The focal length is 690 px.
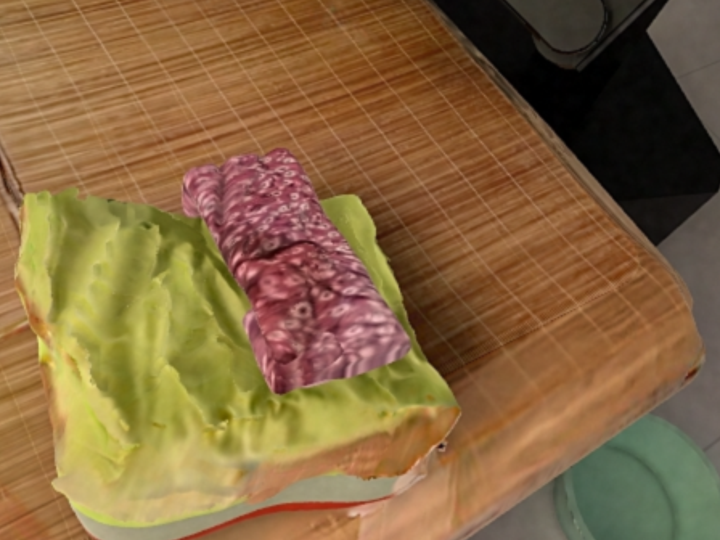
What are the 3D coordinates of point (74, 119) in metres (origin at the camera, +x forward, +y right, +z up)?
(0.834, -0.349, 0.183)

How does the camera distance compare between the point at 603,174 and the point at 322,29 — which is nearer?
the point at 322,29

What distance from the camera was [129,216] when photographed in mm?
665

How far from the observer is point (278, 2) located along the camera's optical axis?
1.030m

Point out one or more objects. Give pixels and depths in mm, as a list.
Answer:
- pink patterned garment (283, 274): 604 mm

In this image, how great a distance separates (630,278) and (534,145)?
23.5cm

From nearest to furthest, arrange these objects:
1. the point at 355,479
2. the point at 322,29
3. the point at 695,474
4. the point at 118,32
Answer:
the point at 355,479, the point at 118,32, the point at 322,29, the point at 695,474

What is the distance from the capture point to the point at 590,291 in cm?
86.1

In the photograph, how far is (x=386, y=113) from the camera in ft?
3.163

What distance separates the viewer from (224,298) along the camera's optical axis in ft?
2.134

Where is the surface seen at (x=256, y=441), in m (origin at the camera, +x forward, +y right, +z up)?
(0.576, -0.089, -0.147)

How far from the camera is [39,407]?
0.642m

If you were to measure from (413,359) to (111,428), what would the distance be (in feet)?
0.953

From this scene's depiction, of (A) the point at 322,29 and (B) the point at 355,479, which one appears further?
(A) the point at 322,29

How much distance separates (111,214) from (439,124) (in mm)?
498

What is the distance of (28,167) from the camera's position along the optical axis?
779mm

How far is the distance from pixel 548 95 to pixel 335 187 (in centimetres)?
75.7

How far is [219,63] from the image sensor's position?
0.941 metres
